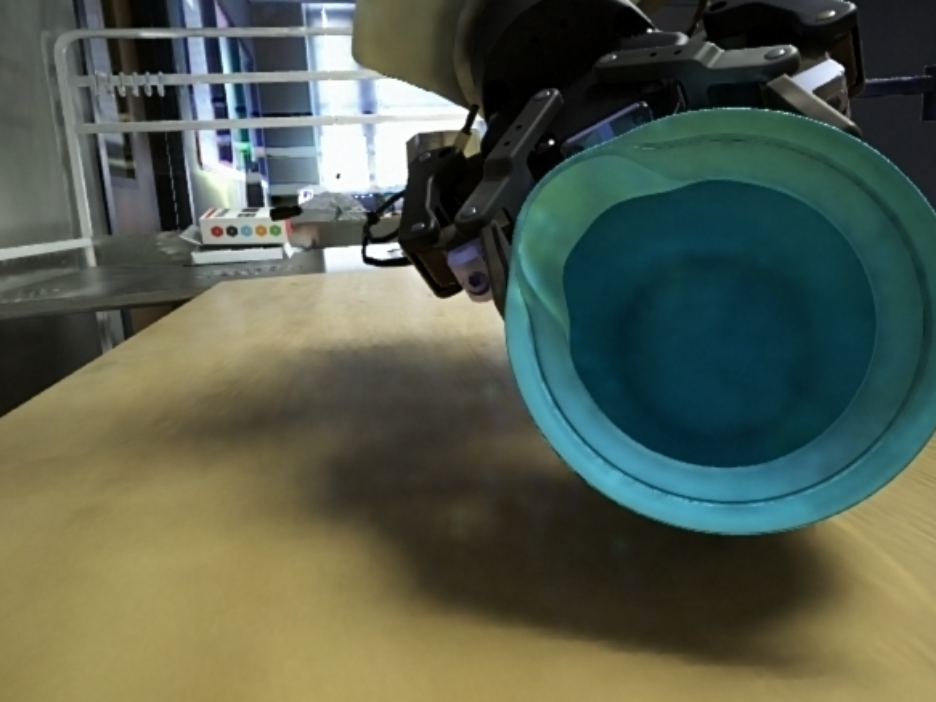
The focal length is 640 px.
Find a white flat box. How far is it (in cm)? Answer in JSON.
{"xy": [211, 251], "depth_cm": 125.6}
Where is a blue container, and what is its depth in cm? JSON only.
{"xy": [800, 360], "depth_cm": 20.7}
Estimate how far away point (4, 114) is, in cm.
110.9
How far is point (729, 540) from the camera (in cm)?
18.2
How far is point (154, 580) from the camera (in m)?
0.179
